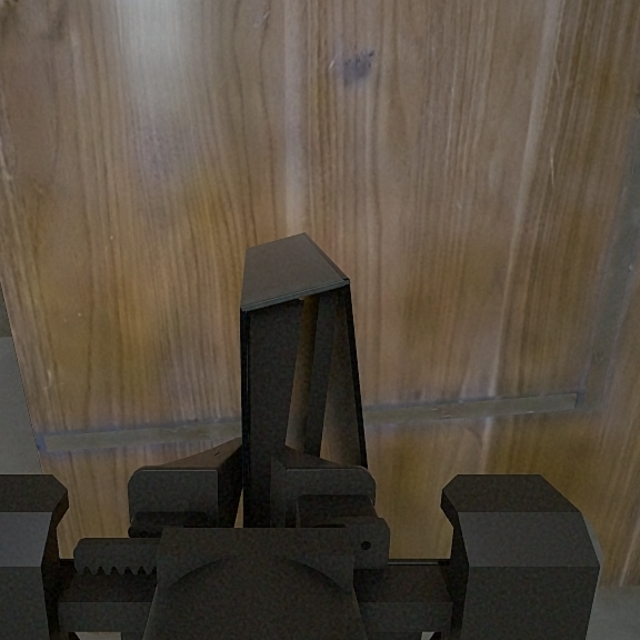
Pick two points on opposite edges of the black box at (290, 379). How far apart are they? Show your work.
True span ~ 4.0 cm
Edges: (241, 380), (358, 378)
Span in pixels = sqrt((358 - 241)**2 + (380 - 378)**2) = 117 px
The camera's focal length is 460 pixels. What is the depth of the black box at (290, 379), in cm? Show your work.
Depth = focal length * true span / span in pixels = 460 * 4.0 / 117 = 15.7 cm
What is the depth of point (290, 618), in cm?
9.5
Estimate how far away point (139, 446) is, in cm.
39.0
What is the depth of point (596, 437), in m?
0.418
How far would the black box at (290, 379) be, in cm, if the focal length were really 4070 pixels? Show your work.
Depth = focal length * true span / span in pixels = 4070 * 4.0 / 117 = 139.1 cm
